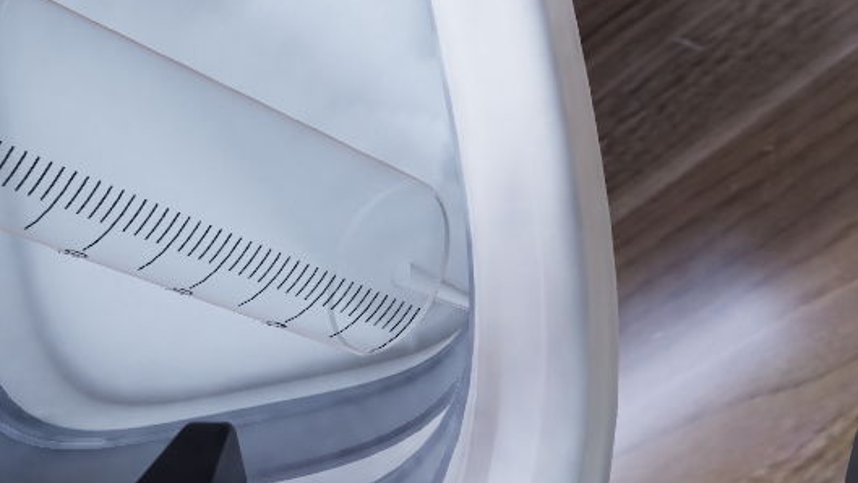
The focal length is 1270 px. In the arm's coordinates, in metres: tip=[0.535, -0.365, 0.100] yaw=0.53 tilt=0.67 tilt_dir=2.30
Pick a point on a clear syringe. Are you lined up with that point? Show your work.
Clear syringe: at (192, 162)
Where the gripper would land if lowered vertically: (592, 390)
Offset right in the image ≈ -0.097 m
Offset up in the image ≈ 0.028 m
Image right, in the arm's axes = (cos(yaw), sin(yaw)) = (cos(0.53), sin(0.53)) = (0.863, 0.506)
Image up, in the arm's axes = (-sin(yaw), cos(yaw)) = (-0.506, 0.863)
Move = offset right × image right + offset up × image up = -0.097 × (0.863, 0.506) + 0.028 × (-0.506, 0.863) = (-0.098, -0.025) m
Target = tip + move = (0.535, -0.365) + (-0.098, -0.025) = (0.437, -0.390) m
Length of the move = √((-0.098)² + (-0.025)²) = 0.101 m
Lined up (within 0.02 m)? 0.101 ≥ 0.02, so no
